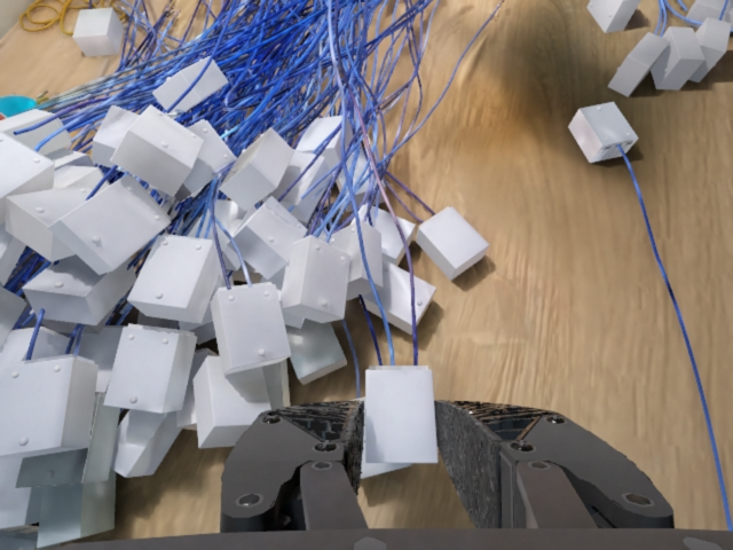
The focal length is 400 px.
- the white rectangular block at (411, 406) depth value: 0.14 m
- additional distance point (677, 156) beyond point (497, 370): 0.06 m
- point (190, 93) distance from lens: 0.21 m
